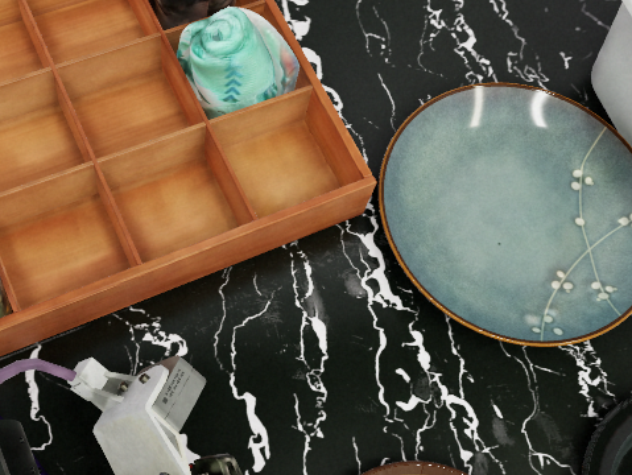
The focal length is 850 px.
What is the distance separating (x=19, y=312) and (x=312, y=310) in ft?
0.662

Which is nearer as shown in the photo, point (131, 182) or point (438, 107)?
point (131, 182)

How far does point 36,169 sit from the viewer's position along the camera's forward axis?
613 mm

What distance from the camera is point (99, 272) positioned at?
23.12 inches

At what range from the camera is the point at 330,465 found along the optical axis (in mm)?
562

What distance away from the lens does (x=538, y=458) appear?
23.06 inches

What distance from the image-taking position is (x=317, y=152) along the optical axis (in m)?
0.654

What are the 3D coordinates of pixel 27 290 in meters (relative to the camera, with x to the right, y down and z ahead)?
(-0.199, 0.037, 0.574)

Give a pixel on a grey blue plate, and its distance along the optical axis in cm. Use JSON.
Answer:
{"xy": [486, 219], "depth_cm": 65.0}

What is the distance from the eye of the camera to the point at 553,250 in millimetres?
648

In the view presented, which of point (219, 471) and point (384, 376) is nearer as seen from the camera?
point (219, 471)

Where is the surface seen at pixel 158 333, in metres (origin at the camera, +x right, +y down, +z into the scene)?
(-0.109, 0.066, 0.582)

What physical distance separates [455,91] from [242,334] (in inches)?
9.96

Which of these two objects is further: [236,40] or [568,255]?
[568,255]

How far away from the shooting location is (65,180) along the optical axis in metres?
0.575

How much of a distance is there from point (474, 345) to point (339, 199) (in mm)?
143

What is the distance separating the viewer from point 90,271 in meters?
0.587

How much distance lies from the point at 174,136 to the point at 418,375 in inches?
9.41
